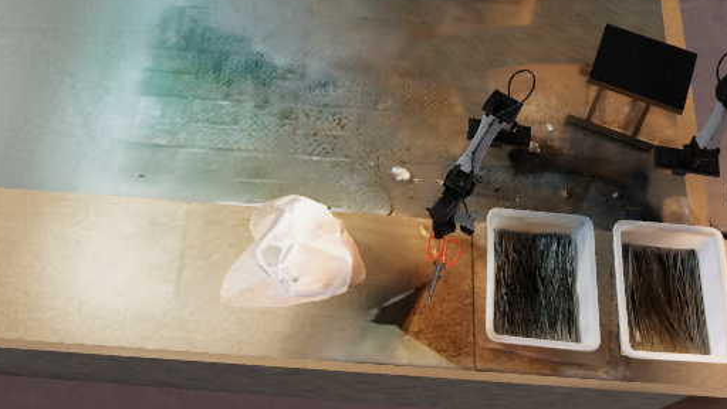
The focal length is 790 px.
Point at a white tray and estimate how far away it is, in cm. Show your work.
Position in the image: (714, 280)
Opposite edges: (675, 224), (675, 360)
Apparent size = 360 − 224 = 136 px
Actual size ≈ 41.2 cm
Distance = focal length × actual size ÷ apparent size = 790 × 41.2 ÷ 136 = 239.3 cm
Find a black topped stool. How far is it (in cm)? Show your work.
Position in the image: (633, 68)
Opposite edges: (616, 137), (650, 37)
Apparent size = √((650 − 616)² + (137 − 37)²) = 106 px
Actual size ≈ 35.6 cm
Distance = focal length × actual size ÷ apparent size = 790 × 35.6 ÷ 106 = 265.3 cm
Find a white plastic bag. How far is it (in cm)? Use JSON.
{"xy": [276, 273], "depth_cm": 215.9}
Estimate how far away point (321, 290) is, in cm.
218.1
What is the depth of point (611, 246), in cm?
247.0
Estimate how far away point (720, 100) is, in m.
2.310
